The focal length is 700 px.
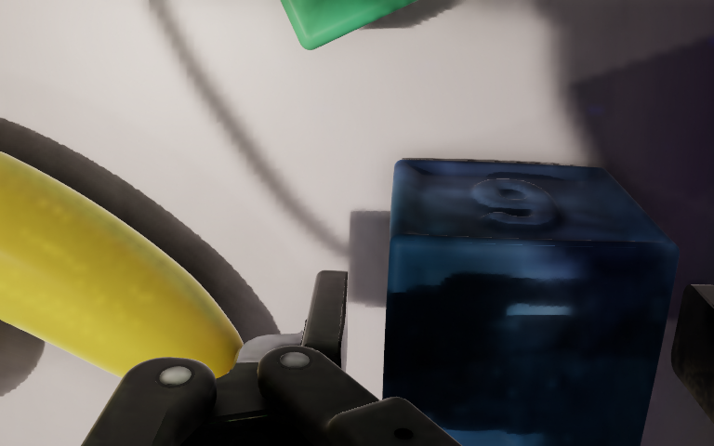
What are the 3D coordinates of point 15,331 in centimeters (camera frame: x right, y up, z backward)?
(-10.2, -3.2, -20.9)

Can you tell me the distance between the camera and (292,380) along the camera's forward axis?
0.108 meters

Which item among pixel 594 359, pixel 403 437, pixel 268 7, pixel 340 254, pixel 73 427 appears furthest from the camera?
pixel 73 427

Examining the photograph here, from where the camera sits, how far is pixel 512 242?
0.136 meters

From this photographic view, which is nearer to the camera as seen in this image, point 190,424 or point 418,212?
point 190,424

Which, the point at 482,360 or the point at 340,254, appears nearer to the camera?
the point at 482,360

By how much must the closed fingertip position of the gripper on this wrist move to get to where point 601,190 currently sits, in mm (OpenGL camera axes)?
(24, 26, 0)

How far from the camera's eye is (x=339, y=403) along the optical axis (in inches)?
4.01

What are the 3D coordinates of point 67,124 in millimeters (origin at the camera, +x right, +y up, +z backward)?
(-78, 26, -188)

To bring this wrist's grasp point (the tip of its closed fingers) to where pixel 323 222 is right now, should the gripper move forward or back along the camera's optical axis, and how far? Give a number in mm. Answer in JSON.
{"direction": "forward", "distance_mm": 25}

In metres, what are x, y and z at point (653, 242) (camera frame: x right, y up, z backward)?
(0.058, -0.004, -0.136)

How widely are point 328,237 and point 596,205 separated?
72 millimetres

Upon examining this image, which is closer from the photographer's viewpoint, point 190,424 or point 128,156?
point 190,424

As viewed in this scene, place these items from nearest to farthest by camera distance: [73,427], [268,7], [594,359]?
1. [594,359]
2. [268,7]
3. [73,427]

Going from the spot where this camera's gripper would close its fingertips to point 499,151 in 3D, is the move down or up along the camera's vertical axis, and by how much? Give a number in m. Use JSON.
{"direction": "up", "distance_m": 0.037}

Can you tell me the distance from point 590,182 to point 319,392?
4.04 inches

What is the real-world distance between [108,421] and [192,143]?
10.4cm

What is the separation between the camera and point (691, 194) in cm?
18.6

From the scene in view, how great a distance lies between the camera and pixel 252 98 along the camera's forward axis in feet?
0.601

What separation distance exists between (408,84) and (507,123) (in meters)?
0.028

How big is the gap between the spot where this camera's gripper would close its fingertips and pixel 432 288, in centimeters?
3.4

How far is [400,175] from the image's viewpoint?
0.173 metres

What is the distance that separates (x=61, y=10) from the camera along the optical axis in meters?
0.178

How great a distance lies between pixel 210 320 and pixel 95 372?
56 mm

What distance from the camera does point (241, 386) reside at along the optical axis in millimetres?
116

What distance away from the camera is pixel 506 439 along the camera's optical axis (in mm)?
152

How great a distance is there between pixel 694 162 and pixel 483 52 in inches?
2.49
